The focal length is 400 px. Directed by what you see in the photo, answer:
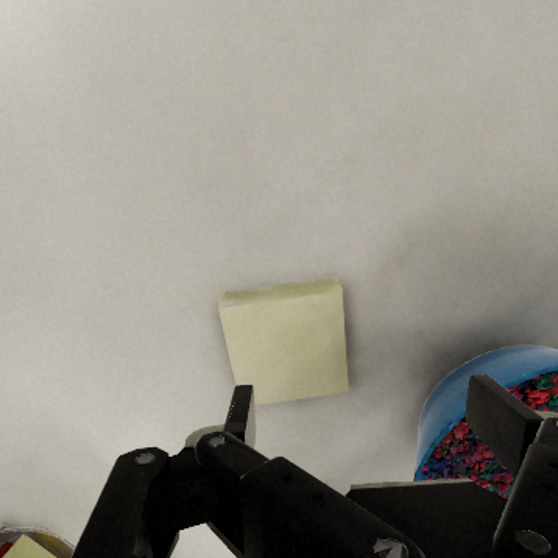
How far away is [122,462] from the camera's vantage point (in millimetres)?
99

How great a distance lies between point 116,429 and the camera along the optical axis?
0.285 m

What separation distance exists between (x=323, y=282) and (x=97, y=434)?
202 millimetres

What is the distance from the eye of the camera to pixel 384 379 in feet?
0.906

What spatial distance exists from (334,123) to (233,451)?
0.579 feet

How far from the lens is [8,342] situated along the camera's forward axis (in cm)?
25.8

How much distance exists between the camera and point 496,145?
0.225 meters

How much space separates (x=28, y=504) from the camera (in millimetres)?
309

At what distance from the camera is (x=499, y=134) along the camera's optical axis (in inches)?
8.78

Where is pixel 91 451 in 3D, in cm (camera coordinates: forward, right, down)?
(29.2, -14.2, 13.7)

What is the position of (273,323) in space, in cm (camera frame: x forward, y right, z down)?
(24.5, -0.2, 3.3)

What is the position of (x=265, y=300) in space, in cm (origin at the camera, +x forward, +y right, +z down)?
(24.2, -0.7, 1.8)

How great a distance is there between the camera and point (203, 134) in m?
0.220

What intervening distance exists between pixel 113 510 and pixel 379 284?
7.96 inches

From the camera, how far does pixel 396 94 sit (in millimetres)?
216
